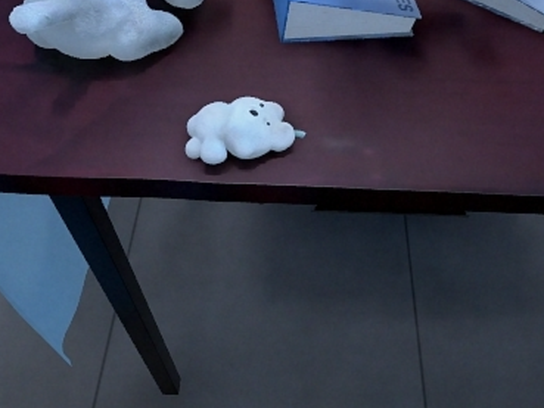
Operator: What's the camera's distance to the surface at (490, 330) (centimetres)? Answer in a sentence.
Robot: Looking through the camera, the surface at (490, 330) is about 111.0 centimetres away.
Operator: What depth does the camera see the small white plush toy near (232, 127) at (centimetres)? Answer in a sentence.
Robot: From the lens, the small white plush toy near (232, 127) is about 39.7 centimetres away.
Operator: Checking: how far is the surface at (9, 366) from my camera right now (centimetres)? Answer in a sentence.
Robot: The surface at (9, 366) is at a depth of 108.7 centimetres.
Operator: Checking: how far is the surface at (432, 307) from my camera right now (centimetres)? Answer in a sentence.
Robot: The range from the camera to the surface at (432, 307) is 114.0 centimetres.
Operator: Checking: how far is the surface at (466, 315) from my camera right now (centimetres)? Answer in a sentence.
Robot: From where the picture was taken, the surface at (466, 315) is about 112.8 centimetres away.
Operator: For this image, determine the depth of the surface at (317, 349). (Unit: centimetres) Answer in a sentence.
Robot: In this image, the depth of the surface at (317, 349) is roughly 109.5 centimetres.
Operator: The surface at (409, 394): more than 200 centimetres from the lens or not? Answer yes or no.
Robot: no
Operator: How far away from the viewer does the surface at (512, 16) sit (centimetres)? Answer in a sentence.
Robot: Seen from the camera, the surface at (512, 16) lies at a depth of 50.6 centimetres.
